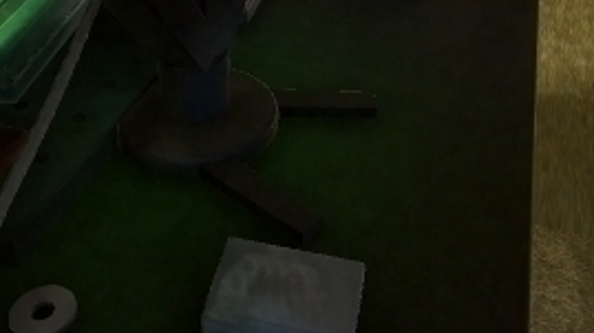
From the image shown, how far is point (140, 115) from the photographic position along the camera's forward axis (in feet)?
0.88

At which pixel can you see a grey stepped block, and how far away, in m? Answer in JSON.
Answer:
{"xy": [292, 329], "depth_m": 0.188}

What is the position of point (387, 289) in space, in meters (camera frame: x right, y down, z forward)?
(0.030, 0.040, 0.218)

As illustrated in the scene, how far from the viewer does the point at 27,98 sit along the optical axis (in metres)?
0.27

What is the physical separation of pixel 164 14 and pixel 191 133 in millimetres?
65

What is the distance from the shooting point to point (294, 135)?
0.28 meters

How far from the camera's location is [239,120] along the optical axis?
268mm

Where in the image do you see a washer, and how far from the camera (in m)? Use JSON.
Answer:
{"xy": [67, 305], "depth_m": 0.207}

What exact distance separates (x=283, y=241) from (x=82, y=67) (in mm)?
129

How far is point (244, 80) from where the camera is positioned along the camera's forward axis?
0.952 feet

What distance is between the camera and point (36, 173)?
23.7 centimetres

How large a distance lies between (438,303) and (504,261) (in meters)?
0.03

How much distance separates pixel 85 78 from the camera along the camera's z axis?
0.931 ft

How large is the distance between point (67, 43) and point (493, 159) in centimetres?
20.1

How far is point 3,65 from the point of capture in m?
0.26

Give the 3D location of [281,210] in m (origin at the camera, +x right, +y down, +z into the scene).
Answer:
(-0.005, 0.015, 0.235)
